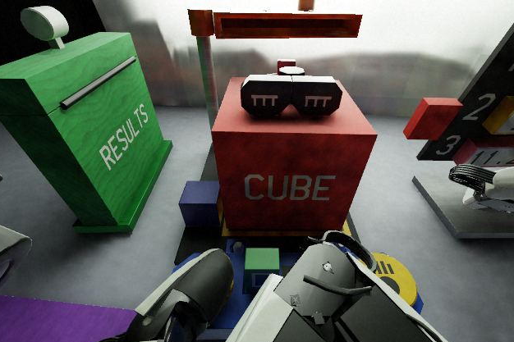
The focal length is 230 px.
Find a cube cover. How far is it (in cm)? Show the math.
Position in the image: (300, 171)
Endpoints: (214, 152), (370, 154)
Size in pixels = sqrt((370 - 214)^2 + (154 - 152)^2) = 156 px
Actual size ≈ 10.2 cm
Distance from the camera = focal length * actual size / size in pixels = 230 * 10.2 / 156 = 15.0 cm
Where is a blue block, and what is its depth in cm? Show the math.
Position in the image: (197, 206)
Endpoints: (200, 181), (200, 226)
Size in pixels = 226 - 181 = 45 px
Actual size ≈ 3.9 cm
Distance from the camera = focal length * actual size / size in pixels = 230 * 3.9 / 45 = 19.9 cm
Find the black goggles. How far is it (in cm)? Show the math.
Position in the image: (267, 100)
Endpoints: (240, 86), (340, 88)
Size in pixels = sqrt((340 - 240)^2 + (88 - 86)^2) = 100 px
Actual size ≈ 6.3 cm
Distance from the camera = focal length * actual size / size in pixels = 230 * 6.3 / 100 = 14.5 cm
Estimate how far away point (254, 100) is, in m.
0.149
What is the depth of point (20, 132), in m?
0.136
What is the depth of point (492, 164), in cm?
20.8
